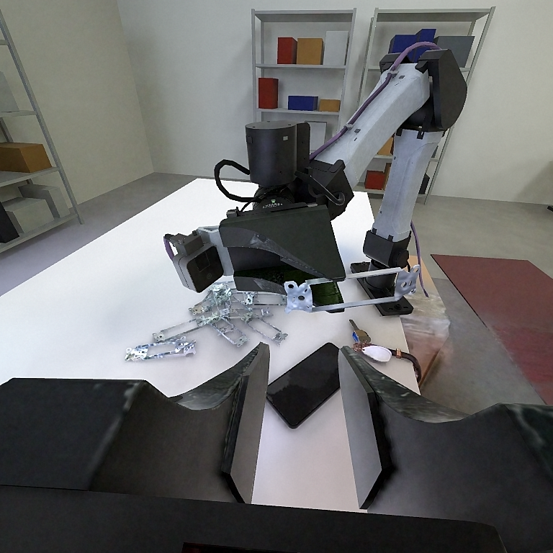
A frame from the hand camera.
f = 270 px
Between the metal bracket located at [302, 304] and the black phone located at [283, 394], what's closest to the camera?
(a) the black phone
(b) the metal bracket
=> b
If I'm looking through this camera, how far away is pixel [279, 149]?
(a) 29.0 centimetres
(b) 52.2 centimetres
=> a
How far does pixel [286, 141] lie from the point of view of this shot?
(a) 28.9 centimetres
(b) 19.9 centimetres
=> a
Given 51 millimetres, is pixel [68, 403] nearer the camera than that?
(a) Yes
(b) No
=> a
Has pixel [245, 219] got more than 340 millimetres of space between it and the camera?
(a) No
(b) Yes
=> a
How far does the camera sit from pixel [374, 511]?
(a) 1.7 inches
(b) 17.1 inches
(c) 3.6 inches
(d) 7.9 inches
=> c
